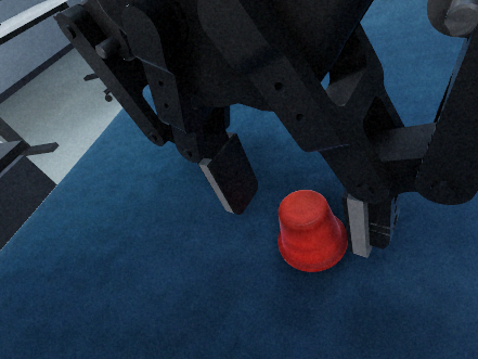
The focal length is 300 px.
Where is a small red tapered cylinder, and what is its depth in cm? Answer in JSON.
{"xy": [317, 227], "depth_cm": 12.2}
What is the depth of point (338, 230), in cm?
13.6
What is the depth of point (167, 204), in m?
0.200
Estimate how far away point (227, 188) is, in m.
0.138
